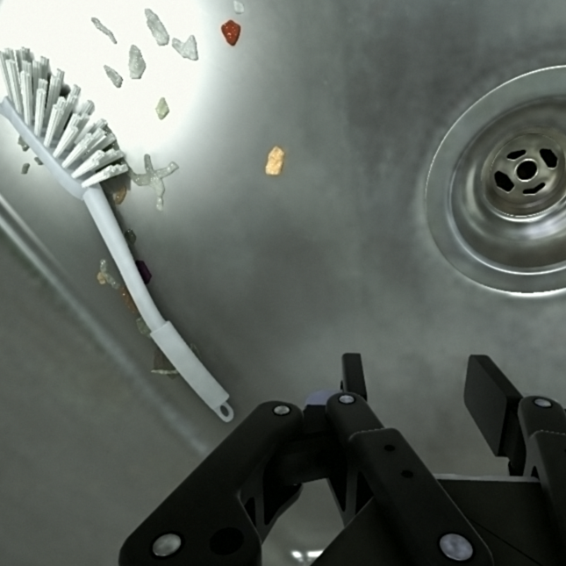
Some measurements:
<question>The spot at (424, 76) or the white brush at (83, 179), farther from camera?
(A) the white brush at (83, 179)
(B) the spot at (424, 76)</question>
<answer>(A)</answer>
<question>Is it more than 0.15 m from the camera to the spot at (177, 446)?
(A) Yes
(B) No</question>
<answer>(A)</answer>
<question>Which one is deeper in the image, the spot at (122, 35) or the spot at (440, 4)?
(A) the spot at (440, 4)
(B) the spot at (122, 35)</question>
<answer>(B)</answer>
<question>At what distance from the camera does the spot at (391, 99) appear?
(A) 0.36 m
(B) 0.20 m</question>
<answer>(B)</answer>
<question>What distance separates the spot at (490, 203) from the camera?
(A) 0.40 m
(B) 0.25 m</question>
<answer>(B)</answer>
<question>Measure the white brush at (83, 179) to the spot at (490, 203), straight line.
(A) 0.24 m
(B) 0.15 m</question>
<answer>(A)</answer>
<question>the depth at the spot at (227, 84)?
(A) 0.23 m
(B) 0.06 m
(C) 0.12 m</question>
<answer>(A)</answer>
